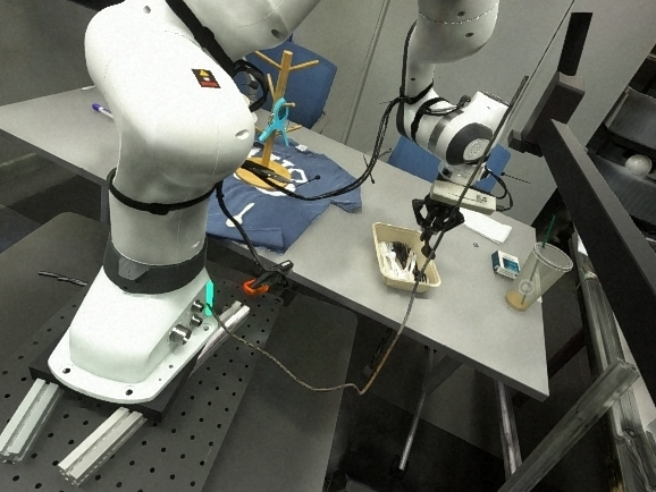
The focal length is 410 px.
From where the camera stands, is the plastic cup at pixel column 526, row 294 or the small box at pixel column 502, row 264 closer? the plastic cup
Range to the wooden mug tree at pixel column 283, row 68? A rough figure will do. Write numbers in words. one hundred two centimetres
Is the turquoise clip at pixel column 277, row 123 more than 64 centimetres from where the picture was taken? yes
distance camera pixel column 344, row 181
A rough figure will do. Write numbers in words. one hundred thirty-one centimetres
Distance, pixel column 237, row 209 to the turquoise clip at pixel column 277, row 123? A rough figure will do. Write numbers in words. twenty-five centimetres
